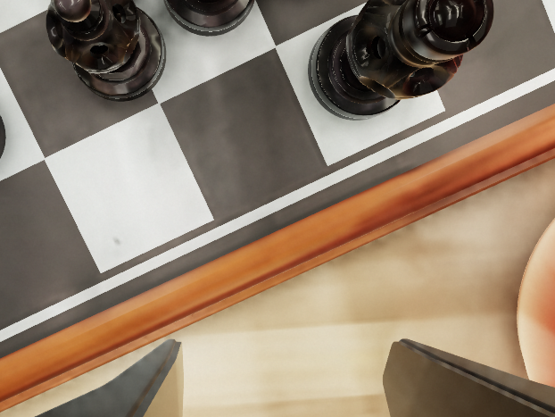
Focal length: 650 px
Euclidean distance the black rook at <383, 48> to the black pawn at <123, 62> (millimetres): 62
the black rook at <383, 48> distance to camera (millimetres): 160
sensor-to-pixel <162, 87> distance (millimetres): 198
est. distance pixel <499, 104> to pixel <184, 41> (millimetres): 99
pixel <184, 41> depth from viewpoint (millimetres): 198
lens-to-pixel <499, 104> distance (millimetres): 210
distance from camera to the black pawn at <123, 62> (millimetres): 156
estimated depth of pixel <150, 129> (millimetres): 199
